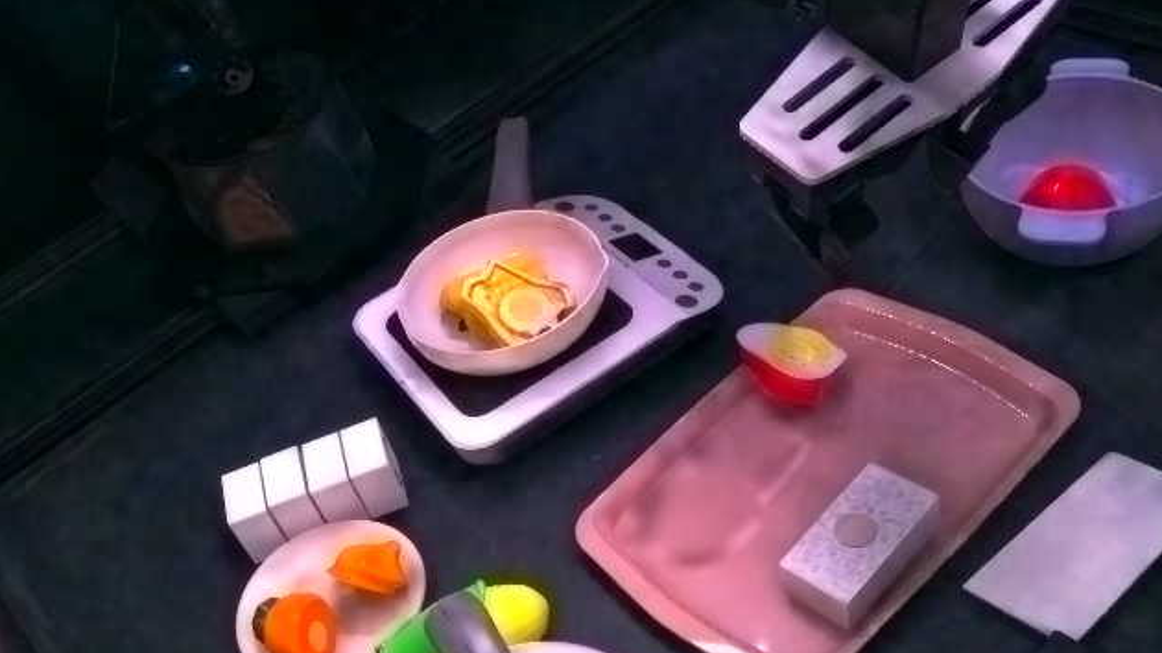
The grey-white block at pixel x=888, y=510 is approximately 0.041 m in width.
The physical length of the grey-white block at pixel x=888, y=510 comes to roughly 0.075 m.
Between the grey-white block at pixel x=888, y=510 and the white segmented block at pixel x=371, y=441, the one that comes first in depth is the grey-white block.
